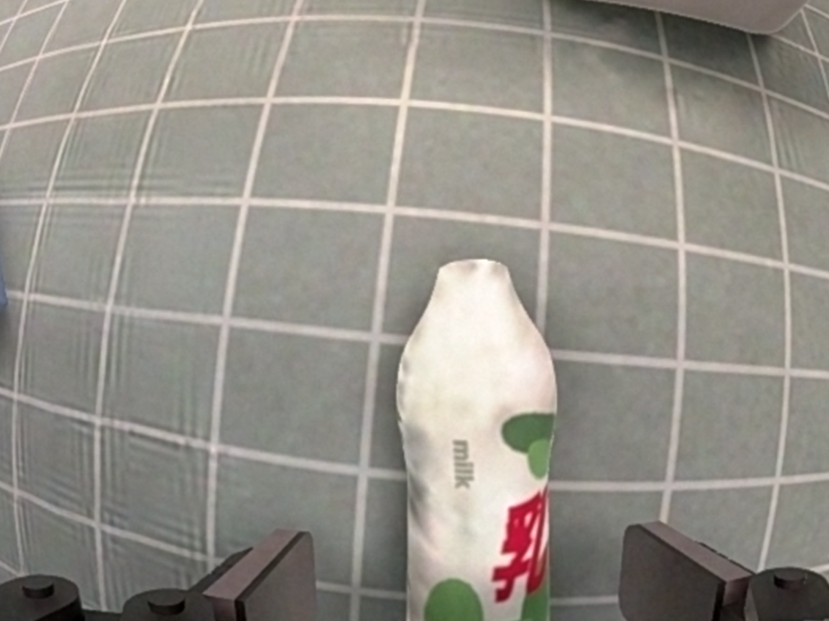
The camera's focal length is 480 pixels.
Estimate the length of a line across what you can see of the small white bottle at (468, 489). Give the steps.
Real size ≈ 3.3 cm
Edges: (407, 489), (547, 489)
Apparent size = 547 - 407 = 140 px
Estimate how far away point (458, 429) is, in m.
0.10
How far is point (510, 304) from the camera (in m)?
0.11
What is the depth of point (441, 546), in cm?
9.6
